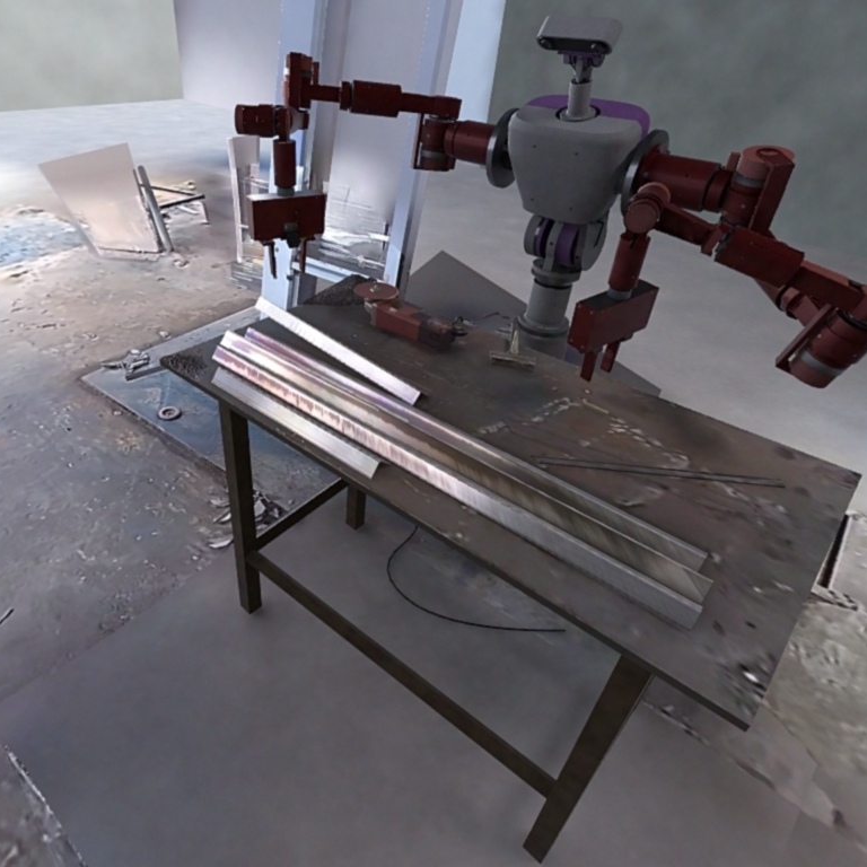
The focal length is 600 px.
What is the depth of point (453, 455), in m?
1.011
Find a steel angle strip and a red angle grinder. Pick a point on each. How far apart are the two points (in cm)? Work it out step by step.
Steel angle strip: pixel (466, 463), depth ~ 99.6 cm
Red angle grinder: pixel (421, 331), depth ~ 135.4 cm
Offset across the image ~ 28.4 cm
Depth offset = 135.4 - 99.6 = 35.8 cm
Total distance = sqrt(offset across the image**2 + depth offset**2) = sqrt(28.4**2 + 35.8**2) = 45.7 cm
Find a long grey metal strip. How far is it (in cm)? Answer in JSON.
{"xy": [312, 334], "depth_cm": 137.3}
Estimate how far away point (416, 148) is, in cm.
155.3
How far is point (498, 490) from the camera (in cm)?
96.1
